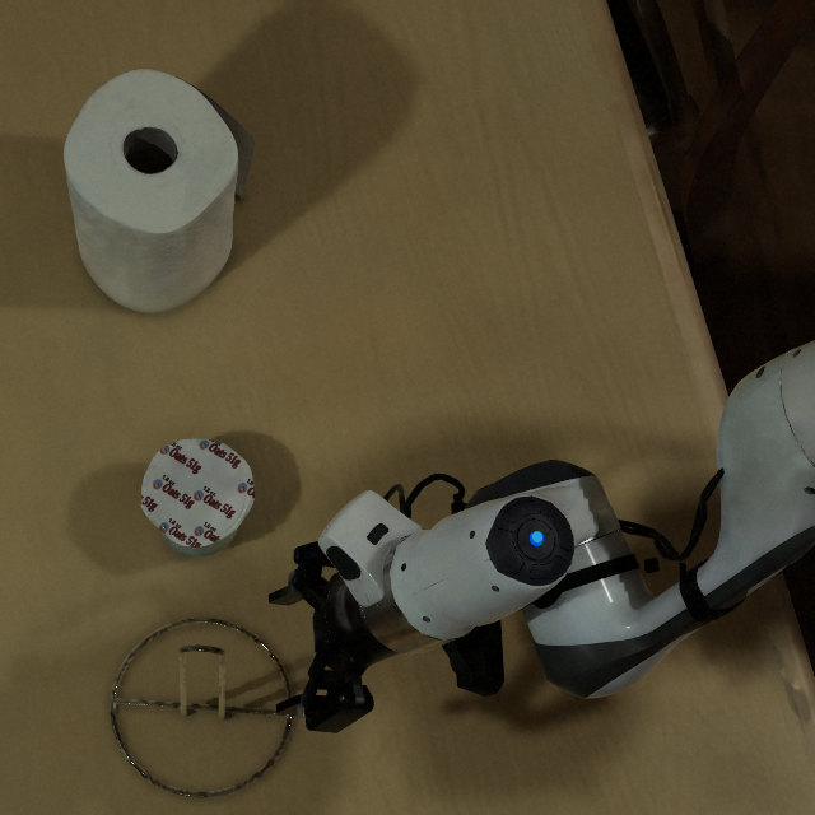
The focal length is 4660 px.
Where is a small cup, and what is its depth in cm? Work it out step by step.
Position in the image: (196, 507)
Edges: (167, 543), (224, 444)
Apparent size = sqrt((224 - 167)^2 + (543 - 444)^2) = 114 px
Real size: about 10.2 cm
Depth = focal length * real size / apparent size = 4660 * 10.2 / 114 = 416.9 cm
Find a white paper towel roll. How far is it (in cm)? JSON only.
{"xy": [158, 155], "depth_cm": 391.8}
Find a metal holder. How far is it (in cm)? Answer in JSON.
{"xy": [182, 662], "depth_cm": 377.6}
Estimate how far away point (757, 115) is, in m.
4.939
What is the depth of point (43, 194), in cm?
412.1
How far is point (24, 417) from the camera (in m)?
4.069
